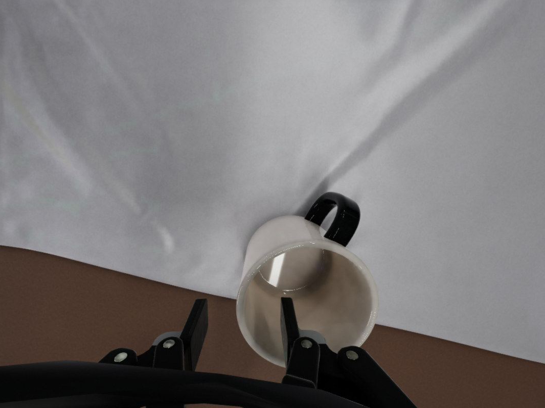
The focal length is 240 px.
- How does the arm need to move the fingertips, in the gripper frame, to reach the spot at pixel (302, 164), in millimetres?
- Estimate: 52 mm to the right, 92 mm up and 89 mm forward.
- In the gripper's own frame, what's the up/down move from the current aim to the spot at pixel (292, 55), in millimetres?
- Roughly 188 mm up.
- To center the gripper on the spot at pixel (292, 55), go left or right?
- Right, I think.
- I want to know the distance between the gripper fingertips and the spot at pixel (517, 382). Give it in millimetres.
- 374 mm in a straight line.
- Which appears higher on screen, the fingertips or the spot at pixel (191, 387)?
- The fingertips are higher in the picture.
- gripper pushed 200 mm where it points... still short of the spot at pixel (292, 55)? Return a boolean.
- False
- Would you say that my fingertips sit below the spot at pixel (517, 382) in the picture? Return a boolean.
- False.
